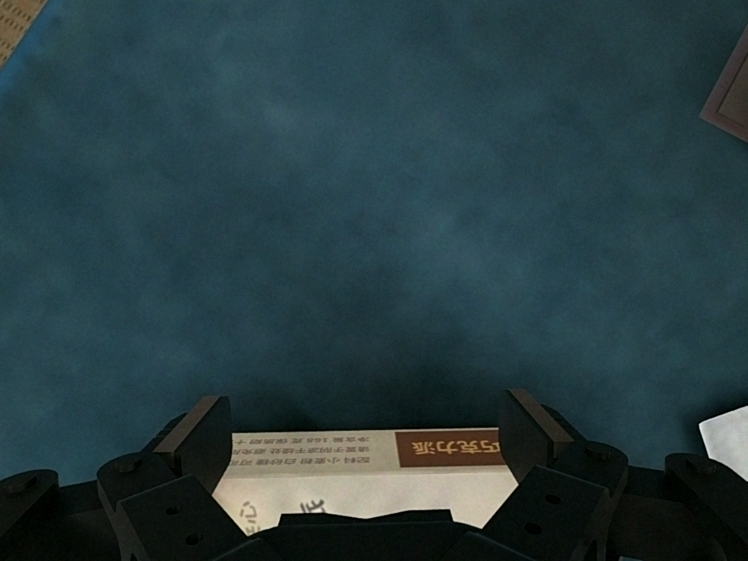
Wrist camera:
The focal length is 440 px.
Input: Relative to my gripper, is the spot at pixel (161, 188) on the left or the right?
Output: Going by the photo, left.
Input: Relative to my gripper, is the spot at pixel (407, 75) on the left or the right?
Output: Going by the photo, right.
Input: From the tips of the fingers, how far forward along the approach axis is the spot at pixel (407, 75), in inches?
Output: Estimated 1.6 inches.
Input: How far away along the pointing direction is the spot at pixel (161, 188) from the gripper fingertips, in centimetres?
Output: Looks like 4.1 centimetres.
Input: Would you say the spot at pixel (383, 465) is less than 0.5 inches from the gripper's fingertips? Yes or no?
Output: no
